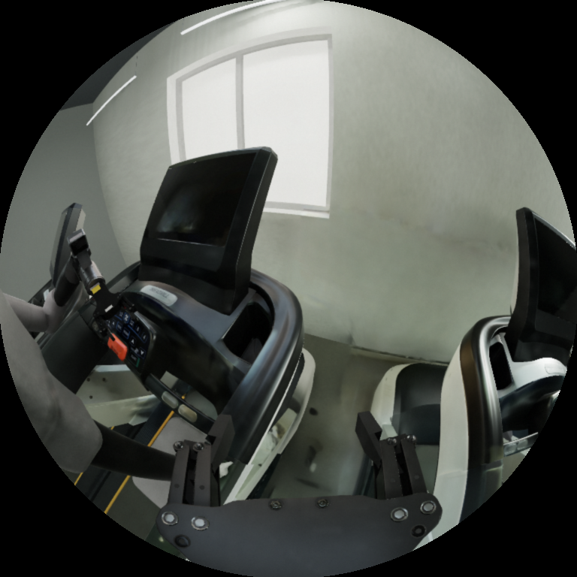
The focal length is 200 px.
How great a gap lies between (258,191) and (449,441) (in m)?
0.909

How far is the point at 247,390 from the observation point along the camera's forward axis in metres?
0.367

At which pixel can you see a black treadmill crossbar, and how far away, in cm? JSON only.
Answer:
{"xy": [198, 421], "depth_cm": 33.9}

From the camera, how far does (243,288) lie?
22.34 inches

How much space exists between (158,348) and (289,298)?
0.383m

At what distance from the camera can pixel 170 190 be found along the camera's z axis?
61.2cm

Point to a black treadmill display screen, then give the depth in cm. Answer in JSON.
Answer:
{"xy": [195, 198], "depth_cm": 55.8}

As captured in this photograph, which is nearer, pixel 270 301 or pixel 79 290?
pixel 270 301

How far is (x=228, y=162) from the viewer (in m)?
0.533

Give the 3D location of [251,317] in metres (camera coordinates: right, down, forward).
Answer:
(-0.113, 0.088, 0.597)

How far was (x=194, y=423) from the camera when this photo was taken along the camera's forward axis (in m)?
0.335

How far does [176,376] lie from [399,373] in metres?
1.383

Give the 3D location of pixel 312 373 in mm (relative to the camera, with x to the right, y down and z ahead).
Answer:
(173, 600, 1328)

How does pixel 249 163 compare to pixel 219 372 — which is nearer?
pixel 219 372

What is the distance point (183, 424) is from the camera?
2.504 feet

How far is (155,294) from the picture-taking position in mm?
537

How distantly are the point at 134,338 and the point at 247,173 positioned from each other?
55.7cm

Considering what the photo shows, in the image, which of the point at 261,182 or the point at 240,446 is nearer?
the point at 240,446

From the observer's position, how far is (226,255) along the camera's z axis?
0.504 metres
